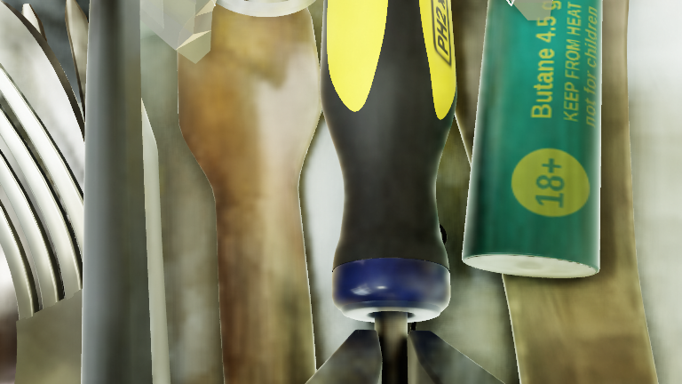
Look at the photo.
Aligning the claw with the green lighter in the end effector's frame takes 1.3 in to the right and 1.9 in up.
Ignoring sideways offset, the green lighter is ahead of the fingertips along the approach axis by 1.0 in.
